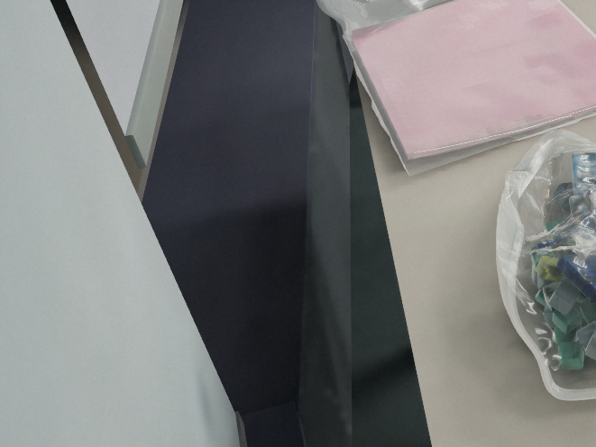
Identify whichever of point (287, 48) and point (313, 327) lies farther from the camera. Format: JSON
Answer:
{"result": "point (287, 48)"}
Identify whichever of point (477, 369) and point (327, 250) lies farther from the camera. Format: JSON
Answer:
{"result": "point (327, 250)"}
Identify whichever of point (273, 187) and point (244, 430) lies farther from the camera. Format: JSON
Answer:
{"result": "point (273, 187)"}
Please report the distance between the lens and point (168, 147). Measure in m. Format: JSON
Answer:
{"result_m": 1.68}
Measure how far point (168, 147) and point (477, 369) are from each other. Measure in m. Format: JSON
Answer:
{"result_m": 1.00}
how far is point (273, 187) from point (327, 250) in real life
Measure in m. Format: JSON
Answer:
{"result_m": 0.24}
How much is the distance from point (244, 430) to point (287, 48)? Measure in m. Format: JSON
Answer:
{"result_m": 0.91}
